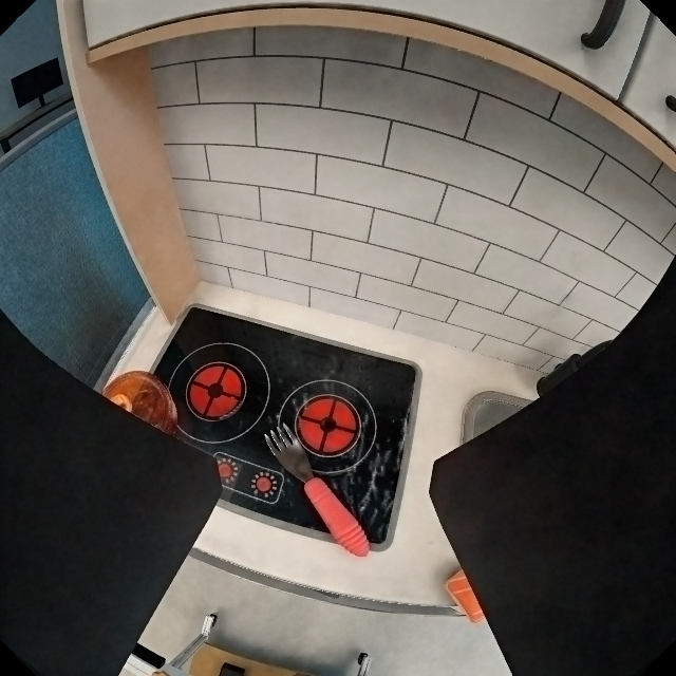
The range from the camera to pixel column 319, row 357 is 31.9 cm.
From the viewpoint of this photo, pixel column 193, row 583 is 64.1 cm away.
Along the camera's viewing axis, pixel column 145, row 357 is 30.1 cm out.
